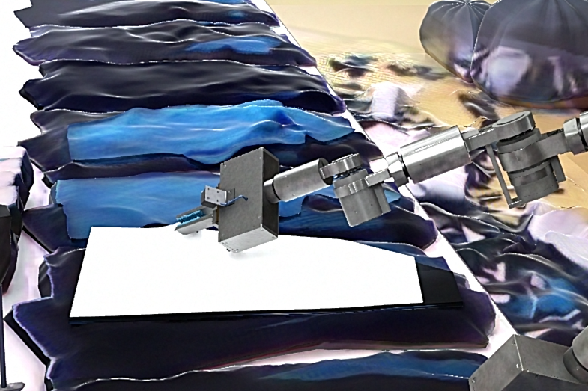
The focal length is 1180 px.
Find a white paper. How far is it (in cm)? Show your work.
Pixel: (182, 271)
Edge pixels: (81, 271), (414, 259)
Apparent size = sqrt((414 - 81)**2 + (271 - 259)**2) = 333 px
Physical size ~ 51.8 cm
Distance from the camera = focal length * physical size / apparent size = 1180 * 51.8 / 333 = 183.6 cm
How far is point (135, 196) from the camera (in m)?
2.079
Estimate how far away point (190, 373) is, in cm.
159.1
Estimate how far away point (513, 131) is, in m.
1.691
